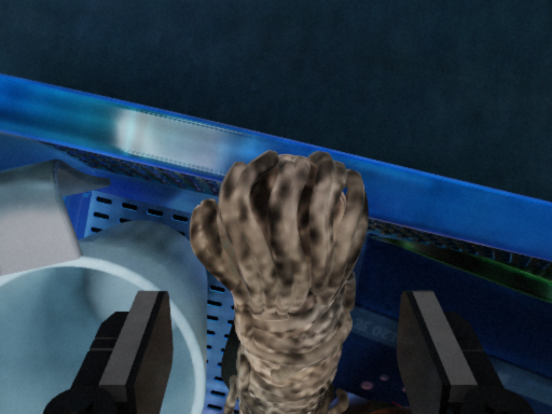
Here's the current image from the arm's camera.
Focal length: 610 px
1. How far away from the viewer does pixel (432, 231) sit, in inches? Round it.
Approx. 7 in.
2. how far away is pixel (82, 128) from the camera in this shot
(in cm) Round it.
Approx. 18 cm.
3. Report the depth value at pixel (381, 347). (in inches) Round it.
Approx. 9 in.
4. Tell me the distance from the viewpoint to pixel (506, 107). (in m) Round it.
Approx. 0.28 m.
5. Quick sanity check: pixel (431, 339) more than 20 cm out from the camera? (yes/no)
No.
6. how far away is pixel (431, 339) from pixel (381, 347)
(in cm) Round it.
Approx. 10 cm.
